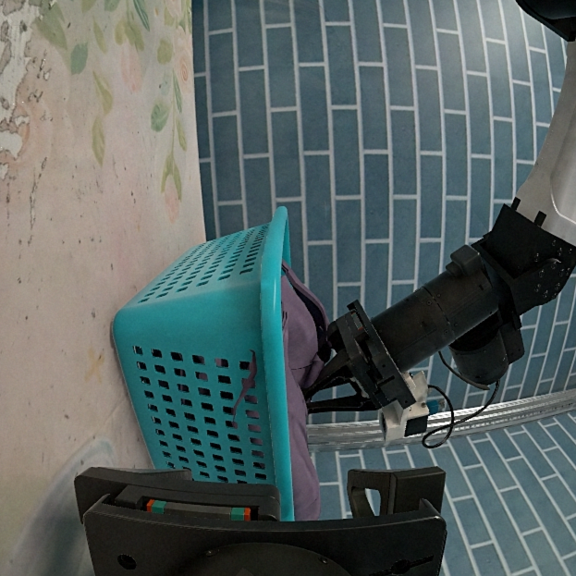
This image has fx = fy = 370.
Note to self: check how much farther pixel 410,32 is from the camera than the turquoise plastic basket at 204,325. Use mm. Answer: Approximately 224 mm.
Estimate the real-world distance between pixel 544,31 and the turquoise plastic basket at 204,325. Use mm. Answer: Roughly 657 mm in a straight line.
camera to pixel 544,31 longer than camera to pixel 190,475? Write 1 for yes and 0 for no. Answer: 1
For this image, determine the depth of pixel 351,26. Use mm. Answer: Around 408 mm.
